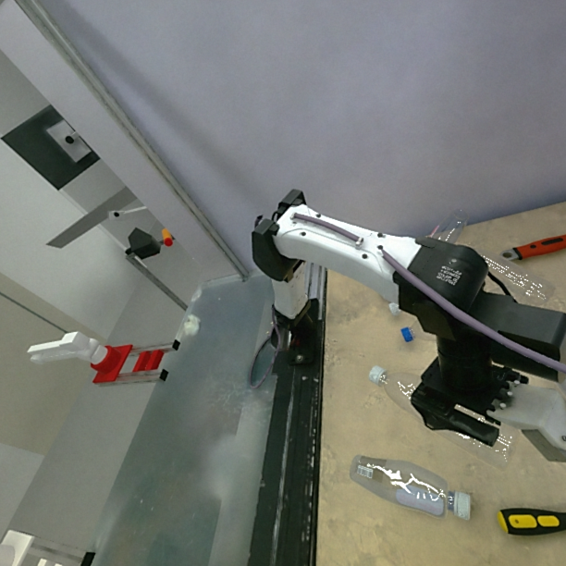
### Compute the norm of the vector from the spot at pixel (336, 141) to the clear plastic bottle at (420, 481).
About 691 mm.

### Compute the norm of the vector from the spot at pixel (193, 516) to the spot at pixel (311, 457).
About 279 mm.

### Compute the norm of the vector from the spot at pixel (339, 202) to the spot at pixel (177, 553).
About 874 mm.

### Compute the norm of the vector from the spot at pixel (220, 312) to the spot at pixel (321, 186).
About 522 mm.

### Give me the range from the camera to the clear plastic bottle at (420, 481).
About 473 mm.

